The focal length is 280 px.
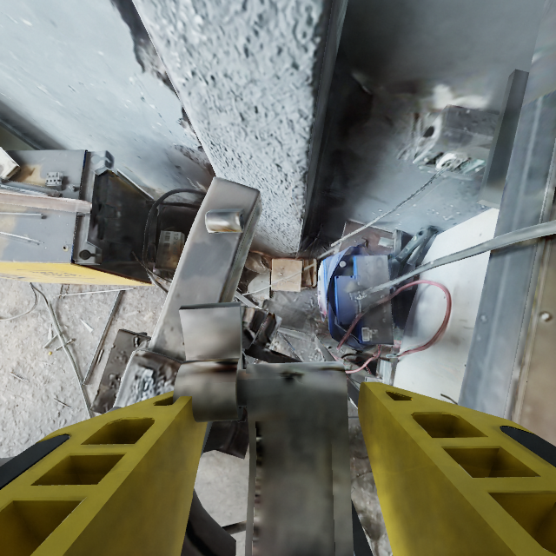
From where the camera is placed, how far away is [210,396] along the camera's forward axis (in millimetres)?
77

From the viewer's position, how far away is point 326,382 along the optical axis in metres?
0.082

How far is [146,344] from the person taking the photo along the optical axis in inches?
12.87

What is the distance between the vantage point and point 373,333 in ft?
2.138

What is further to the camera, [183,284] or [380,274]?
[380,274]

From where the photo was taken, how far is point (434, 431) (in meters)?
0.067

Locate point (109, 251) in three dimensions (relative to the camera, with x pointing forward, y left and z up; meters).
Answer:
(0.756, 0.462, 0.073)

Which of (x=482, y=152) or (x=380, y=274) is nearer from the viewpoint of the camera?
(x=482, y=152)

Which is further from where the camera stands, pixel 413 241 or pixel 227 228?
pixel 413 241

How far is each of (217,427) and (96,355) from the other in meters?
1.007

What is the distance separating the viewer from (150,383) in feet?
0.765

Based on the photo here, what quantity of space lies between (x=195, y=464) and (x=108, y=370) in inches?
12.13

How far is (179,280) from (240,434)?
0.637ft

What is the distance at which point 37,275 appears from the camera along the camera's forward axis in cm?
84.5

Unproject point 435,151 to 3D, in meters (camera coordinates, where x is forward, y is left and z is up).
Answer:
(0.400, -0.229, 0.184)

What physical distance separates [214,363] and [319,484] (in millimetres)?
45

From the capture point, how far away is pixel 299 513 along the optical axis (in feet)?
0.250
